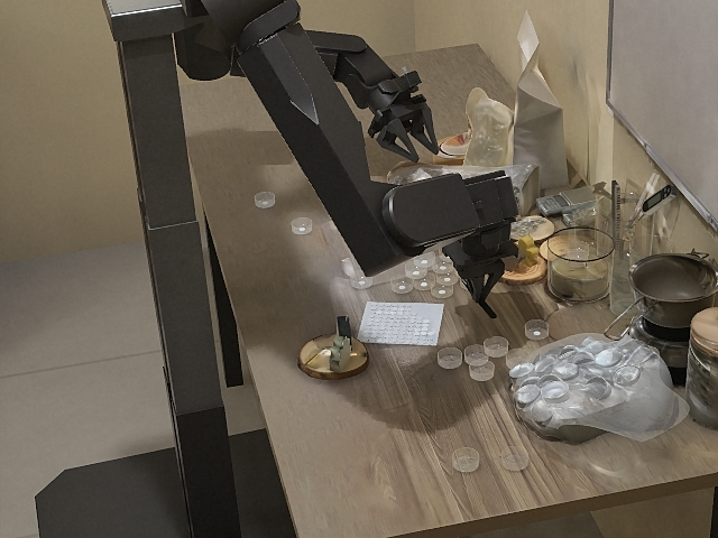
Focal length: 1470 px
1. Do you think the spot at column 266, row 472 or the steel melting pot at column 669, row 286 is closer to the camera?
the steel melting pot at column 669, row 286
2. Which has the larger distance to the camera, the wooden coaster at column 312, row 358 or the beige bag at column 542, row 145?
the beige bag
3. Where along the depth axis is the spot at column 631, row 489, counting from the camera in cm?
about 194 centimeters
4. Give the depth of the spot at column 7, row 364 relative to the camera. Answer in cm.
about 358 centimeters
5. Depth reading at the spot at column 551, row 205 in cm?
about 257 centimeters
6. How much distance lies between the beige bag at column 542, row 145 and the steel melting pot at column 669, row 286, point to point in cm?
about 50 centimeters
7. How far away from the viewer does the spot at column 301, row 419 sit in cm?
about 211 centimeters
